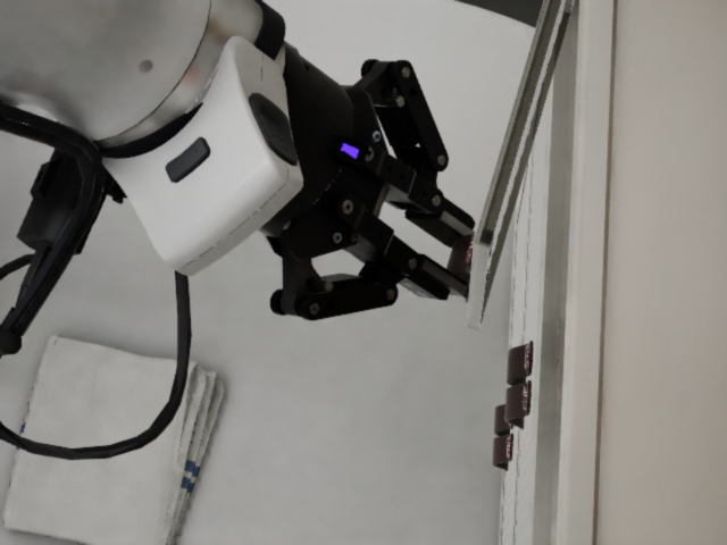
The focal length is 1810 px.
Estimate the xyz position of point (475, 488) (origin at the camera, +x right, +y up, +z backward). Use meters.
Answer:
(0.095, -0.184, -1.541)

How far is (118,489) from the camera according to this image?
1.532 m

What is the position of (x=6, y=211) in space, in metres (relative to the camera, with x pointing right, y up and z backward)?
(-0.317, 0.054, -1.606)

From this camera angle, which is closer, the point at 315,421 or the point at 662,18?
the point at 662,18

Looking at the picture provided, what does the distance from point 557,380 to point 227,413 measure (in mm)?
631

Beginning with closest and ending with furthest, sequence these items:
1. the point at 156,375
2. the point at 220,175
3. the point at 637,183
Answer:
the point at 220,175, the point at 637,183, the point at 156,375

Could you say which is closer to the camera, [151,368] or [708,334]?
[708,334]

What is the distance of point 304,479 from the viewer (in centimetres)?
154.7

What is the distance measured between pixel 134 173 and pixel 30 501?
865mm

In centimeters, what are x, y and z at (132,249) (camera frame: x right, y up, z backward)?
(-20.4, 2.1, -159.5)

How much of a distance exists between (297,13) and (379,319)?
292 mm

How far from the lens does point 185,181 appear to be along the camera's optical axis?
0.707m

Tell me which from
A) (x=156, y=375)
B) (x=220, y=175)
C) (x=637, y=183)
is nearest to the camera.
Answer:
(x=220, y=175)

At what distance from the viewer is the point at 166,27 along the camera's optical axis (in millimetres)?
695

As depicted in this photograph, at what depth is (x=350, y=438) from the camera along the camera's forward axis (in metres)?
1.553

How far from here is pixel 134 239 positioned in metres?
1.597

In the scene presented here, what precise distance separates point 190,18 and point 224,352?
0.890 metres

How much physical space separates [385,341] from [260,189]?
88.6 centimetres

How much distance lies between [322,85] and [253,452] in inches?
32.29

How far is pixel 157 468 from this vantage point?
153.4 cm

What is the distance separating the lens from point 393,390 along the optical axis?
1561 millimetres

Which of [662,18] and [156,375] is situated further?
[156,375]

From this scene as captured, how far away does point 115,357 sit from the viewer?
1.557 meters
